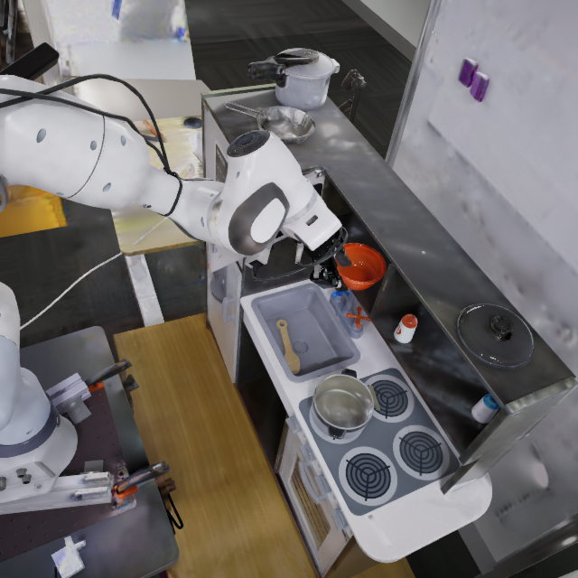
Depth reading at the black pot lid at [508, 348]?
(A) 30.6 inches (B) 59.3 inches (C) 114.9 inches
A
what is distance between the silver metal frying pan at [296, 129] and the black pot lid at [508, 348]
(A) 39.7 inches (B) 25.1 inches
B
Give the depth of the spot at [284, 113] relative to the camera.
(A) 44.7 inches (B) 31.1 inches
A
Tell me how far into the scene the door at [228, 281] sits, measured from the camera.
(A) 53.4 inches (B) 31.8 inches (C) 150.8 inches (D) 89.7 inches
A
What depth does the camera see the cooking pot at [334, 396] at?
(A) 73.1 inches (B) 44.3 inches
B
